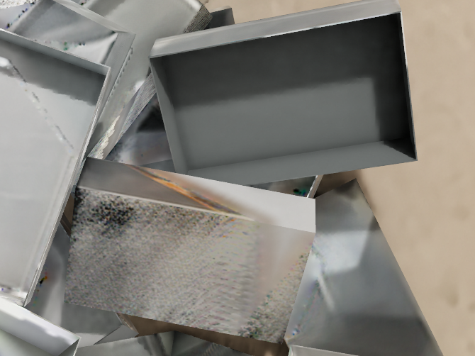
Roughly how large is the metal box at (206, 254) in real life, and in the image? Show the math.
Actual size ≈ 20.0 cm
Edges: (71, 229), (303, 272)
Size in pixels = √((303 − 71)² + (272 − 229)²) = 236 px
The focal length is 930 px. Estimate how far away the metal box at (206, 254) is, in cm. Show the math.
Distance from the camera = focal length × actual size / size in pixels = 930 × 20.0 / 236 = 78.8 cm
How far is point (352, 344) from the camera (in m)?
0.889
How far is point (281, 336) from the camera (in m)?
0.838
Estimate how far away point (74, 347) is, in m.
0.724
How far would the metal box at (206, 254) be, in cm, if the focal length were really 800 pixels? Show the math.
Distance from the camera = focal length × actual size / size in pixels = 800 × 20.0 / 236 = 67.8 cm
